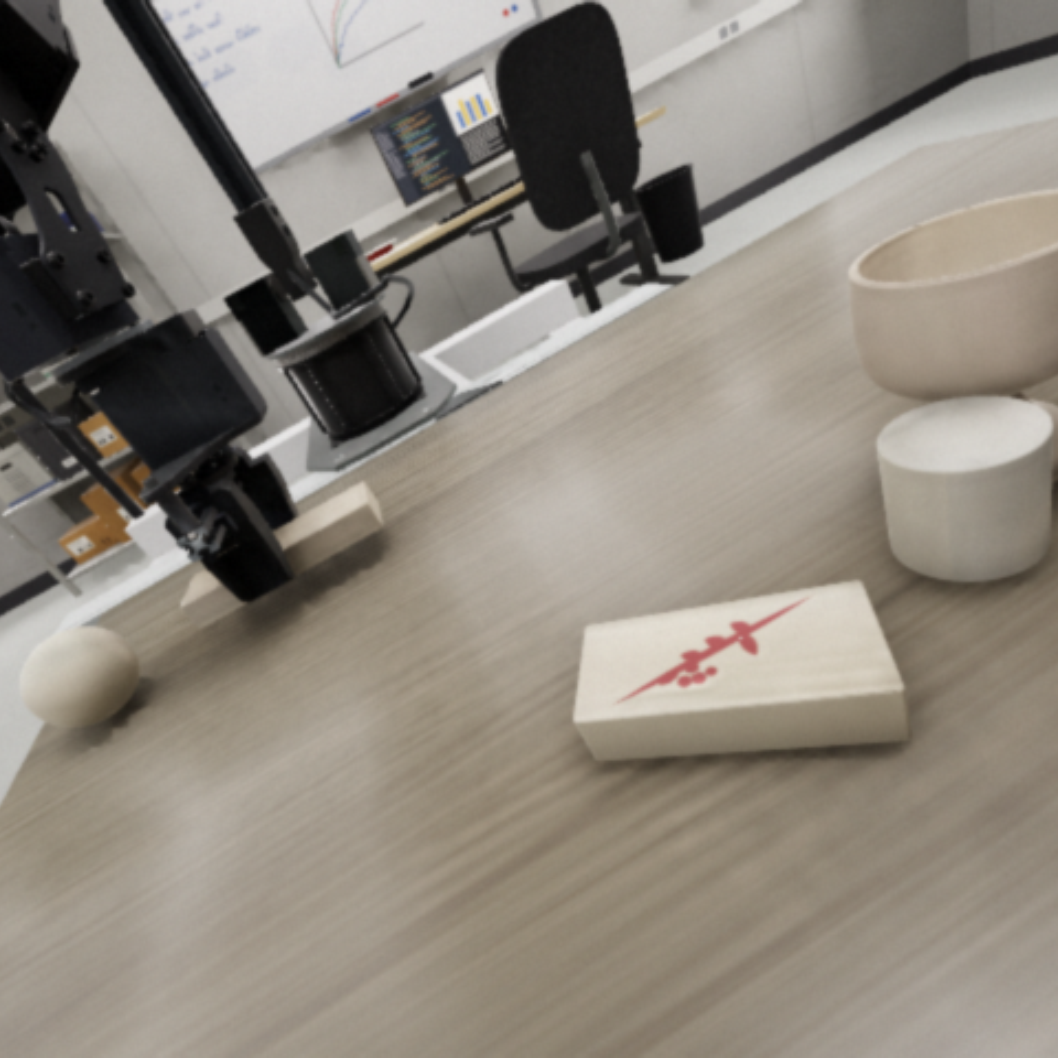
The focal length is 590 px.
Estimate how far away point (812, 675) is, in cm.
11.1
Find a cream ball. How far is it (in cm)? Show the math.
Location: (76, 657)
Edge pixels: (79, 628), (79, 726)
Size in the image = 726 - 628 = 98 px
Physical size: about 3.9 cm
Depth = focal length * physical size / size in the image = 590 * 3.9 / 98 = 23.5 cm
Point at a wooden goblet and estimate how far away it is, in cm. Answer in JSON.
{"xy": [1039, 307], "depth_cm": 11.5}
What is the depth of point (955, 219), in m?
0.146
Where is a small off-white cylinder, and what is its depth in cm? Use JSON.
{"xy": [984, 457], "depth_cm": 11.5}
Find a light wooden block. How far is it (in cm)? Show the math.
Location: (333, 536)
Edge pixels: (284, 553), (376, 502)
Size in the image = sqrt((376 - 284)^2 + (553 - 502)^2) = 105 px
Physical size: about 4.5 cm
Depth = focal length * physical size / size in the image = 590 * 4.5 / 105 = 25.3 cm
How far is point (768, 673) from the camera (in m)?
0.115
